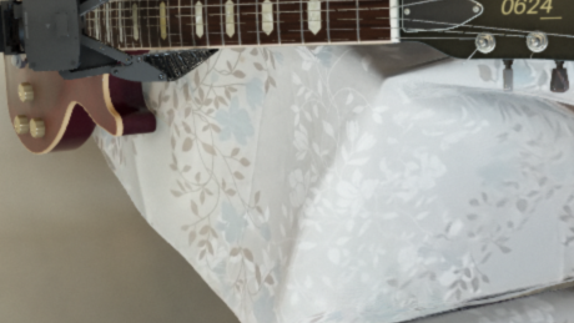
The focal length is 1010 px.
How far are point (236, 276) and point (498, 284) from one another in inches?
11.59

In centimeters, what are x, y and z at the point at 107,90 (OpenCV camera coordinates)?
(-19.3, -7.7, 108.5)

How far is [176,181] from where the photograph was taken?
109.3 centimetres

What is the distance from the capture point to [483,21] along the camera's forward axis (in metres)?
0.688

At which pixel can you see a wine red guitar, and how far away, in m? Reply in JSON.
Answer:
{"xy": [502, 24], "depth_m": 0.681}

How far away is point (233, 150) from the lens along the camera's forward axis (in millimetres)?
1031

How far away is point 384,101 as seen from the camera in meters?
0.853

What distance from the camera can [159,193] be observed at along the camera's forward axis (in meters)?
1.119

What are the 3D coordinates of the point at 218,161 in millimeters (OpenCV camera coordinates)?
(-71, 0, 1049)

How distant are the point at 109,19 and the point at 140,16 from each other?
0.204ft

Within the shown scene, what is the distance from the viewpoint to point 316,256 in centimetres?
96.6

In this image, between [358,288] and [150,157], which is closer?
[358,288]

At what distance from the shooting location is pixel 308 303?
1.000 m

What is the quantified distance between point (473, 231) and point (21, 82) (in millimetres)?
587

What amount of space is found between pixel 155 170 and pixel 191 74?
138 millimetres

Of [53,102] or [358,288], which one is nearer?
[358,288]

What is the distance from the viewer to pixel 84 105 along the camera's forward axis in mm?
1132

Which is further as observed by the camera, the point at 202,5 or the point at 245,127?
the point at 245,127
